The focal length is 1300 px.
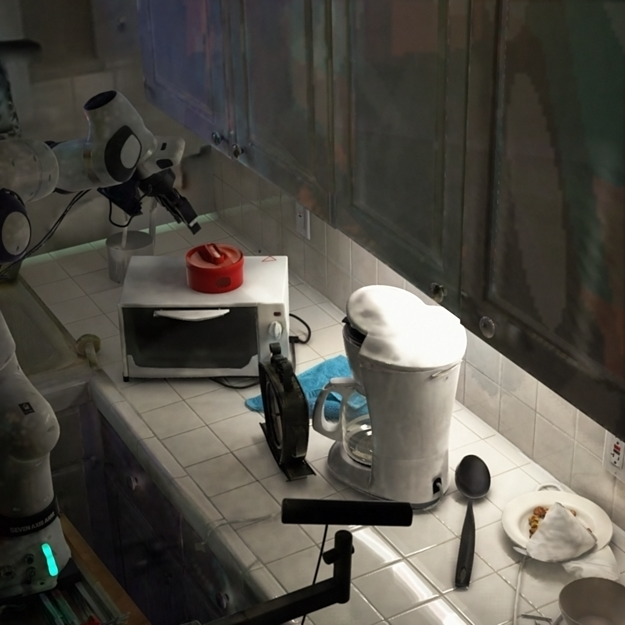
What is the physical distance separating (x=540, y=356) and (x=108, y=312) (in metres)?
1.471

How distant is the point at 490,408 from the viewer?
2.573m

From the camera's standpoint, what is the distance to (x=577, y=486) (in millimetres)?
2380

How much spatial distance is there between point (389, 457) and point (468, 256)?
52.7 centimetres

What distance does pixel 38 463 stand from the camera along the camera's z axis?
2223 mm

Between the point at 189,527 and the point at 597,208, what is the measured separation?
1144 mm

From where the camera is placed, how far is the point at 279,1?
7.401ft

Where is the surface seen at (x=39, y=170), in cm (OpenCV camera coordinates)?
(-45.7, -23.8, 217.1)

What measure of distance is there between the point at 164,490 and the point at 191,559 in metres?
0.141

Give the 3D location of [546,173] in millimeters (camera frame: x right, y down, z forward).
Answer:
(308, -183, 1711)

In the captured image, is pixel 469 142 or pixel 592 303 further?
pixel 469 142

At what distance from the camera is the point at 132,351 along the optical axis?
2.729 metres

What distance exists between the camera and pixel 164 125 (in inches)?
132.57

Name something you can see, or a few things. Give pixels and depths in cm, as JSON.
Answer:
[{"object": "white coffee maker", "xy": [416, 434], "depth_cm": 228.5}, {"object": "white toaster oven", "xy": [218, 330], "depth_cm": 269.3}, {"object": "red lidded container", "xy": [204, 260], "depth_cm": 271.1}, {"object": "crumpled white napkin", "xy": [570, 541], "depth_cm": 218.2}, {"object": "black serving spoon", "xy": [474, 468], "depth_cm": 243.3}]

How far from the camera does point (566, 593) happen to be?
2.089m

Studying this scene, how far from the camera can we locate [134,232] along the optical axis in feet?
10.584

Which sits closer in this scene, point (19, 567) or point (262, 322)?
point (19, 567)
